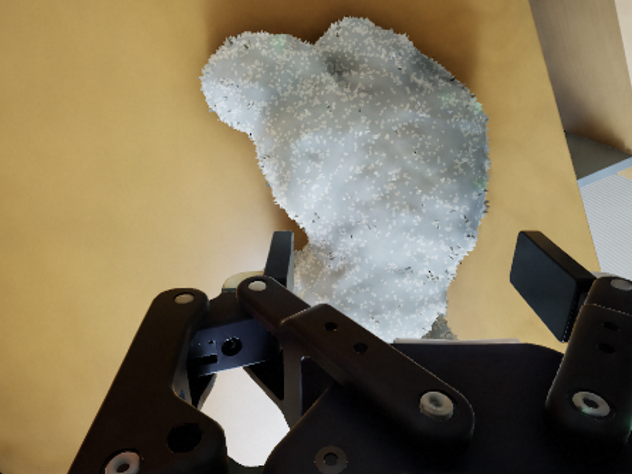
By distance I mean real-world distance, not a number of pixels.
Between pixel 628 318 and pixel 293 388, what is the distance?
7.5cm

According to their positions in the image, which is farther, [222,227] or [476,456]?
[222,227]

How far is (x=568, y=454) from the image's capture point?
71mm

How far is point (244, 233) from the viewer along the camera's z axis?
0.747ft

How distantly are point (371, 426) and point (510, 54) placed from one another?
18.0cm

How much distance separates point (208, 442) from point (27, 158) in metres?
0.201

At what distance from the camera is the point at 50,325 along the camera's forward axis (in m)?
0.251

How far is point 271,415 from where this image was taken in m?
0.281

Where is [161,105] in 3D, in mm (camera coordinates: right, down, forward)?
(-73, -62, 200)

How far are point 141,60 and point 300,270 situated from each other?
11.8 centimetres

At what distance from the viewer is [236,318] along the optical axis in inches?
4.35

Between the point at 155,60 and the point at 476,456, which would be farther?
the point at 155,60

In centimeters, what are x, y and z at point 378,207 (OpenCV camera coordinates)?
(2.2, -1.0, 15.3)

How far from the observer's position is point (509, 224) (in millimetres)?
227

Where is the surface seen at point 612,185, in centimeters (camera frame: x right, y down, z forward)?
(68.5, -12.0, 101.4)

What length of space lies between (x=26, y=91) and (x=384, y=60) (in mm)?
164

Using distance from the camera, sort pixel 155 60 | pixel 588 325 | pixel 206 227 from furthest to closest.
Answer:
1. pixel 206 227
2. pixel 155 60
3. pixel 588 325

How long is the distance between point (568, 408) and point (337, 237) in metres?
0.101

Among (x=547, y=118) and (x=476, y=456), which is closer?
(x=476, y=456)

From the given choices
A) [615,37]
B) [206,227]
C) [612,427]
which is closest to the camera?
[612,427]

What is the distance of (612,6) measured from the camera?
44.4cm

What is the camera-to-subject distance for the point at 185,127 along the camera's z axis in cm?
20.5

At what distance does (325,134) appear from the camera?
15.1 cm
